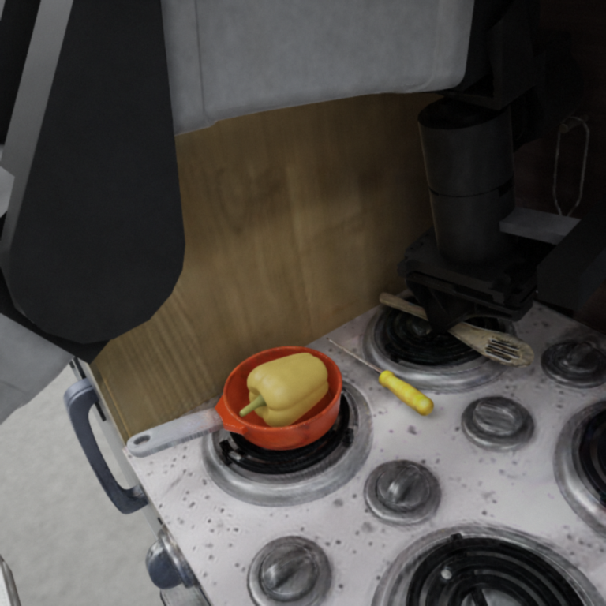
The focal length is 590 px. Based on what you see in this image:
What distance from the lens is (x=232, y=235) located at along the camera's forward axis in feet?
1.493

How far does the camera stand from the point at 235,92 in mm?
233

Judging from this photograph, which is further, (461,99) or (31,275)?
(461,99)

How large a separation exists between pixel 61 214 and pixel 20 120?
0.032 meters

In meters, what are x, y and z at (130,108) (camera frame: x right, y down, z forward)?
(-0.055, -0.062, 0.189)

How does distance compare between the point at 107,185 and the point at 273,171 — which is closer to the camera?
the point at 107,185

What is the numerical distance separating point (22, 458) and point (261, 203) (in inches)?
44.39

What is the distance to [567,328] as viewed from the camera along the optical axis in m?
0.525

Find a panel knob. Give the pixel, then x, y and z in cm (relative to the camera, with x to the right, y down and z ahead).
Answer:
[156,559], at (-10.9, 19.0, 43.9)

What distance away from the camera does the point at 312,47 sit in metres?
0.251

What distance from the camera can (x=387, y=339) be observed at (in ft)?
1.768

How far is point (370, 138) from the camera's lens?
49.4 centimetres

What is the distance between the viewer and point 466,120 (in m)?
0.357

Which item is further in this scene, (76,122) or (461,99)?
(461,99)

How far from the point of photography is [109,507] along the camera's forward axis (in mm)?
1178

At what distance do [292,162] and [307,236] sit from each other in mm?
67

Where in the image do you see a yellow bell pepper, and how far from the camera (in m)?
[301, 390], 0.430 m

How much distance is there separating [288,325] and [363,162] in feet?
0.514

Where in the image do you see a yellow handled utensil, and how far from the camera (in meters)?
[402, 390], 0.472 meters

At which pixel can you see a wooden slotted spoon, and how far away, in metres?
[478, 342], 0.493 metres

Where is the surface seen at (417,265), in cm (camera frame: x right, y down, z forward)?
(8.5, -2.8, 44.2)
